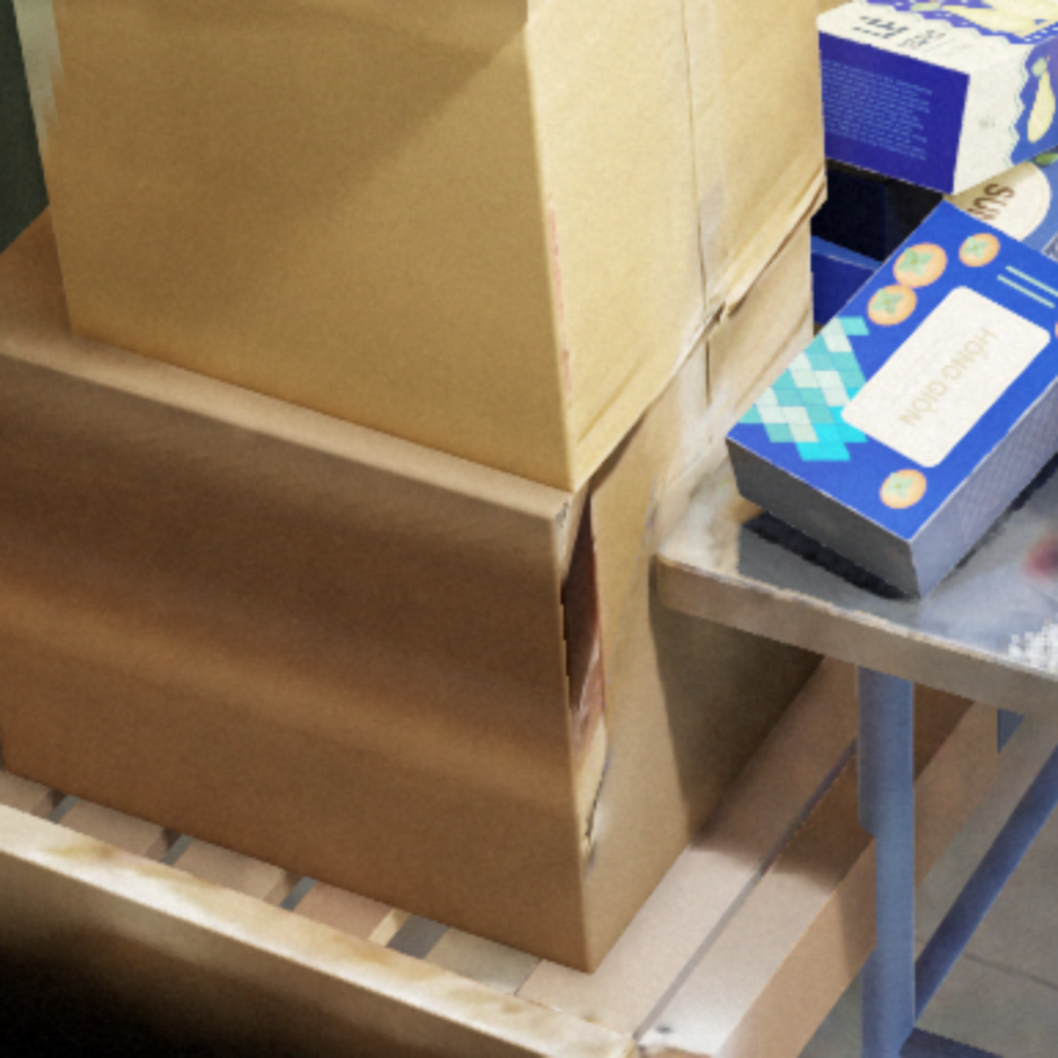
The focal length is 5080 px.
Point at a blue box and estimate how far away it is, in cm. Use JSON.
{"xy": [935, 454], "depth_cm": 220.0}
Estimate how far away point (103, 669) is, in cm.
237.6
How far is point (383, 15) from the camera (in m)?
2.044
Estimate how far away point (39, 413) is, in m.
2.286
